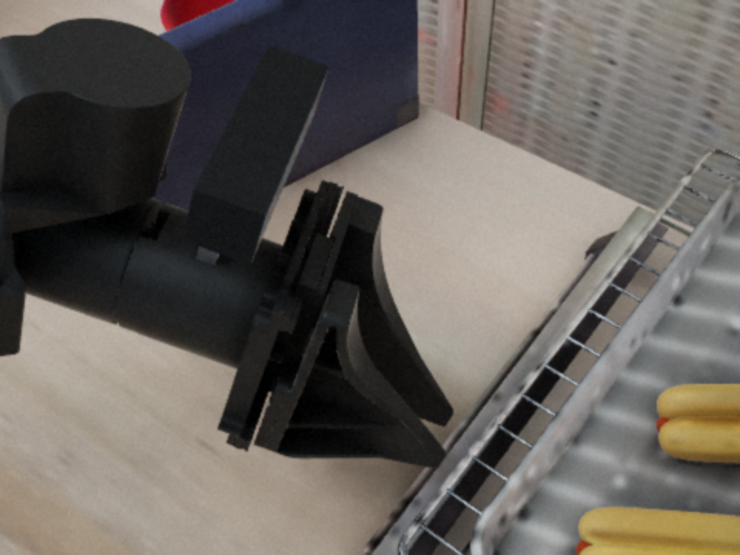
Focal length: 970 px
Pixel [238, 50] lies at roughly 54.9 cm from the camera.
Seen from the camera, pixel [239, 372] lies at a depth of 39.3 cm.
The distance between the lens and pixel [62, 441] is 54.4 cm.
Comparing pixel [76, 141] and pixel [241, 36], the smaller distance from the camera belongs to pixel [76, 141].
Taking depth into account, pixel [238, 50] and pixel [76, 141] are 22.0 cm apart.
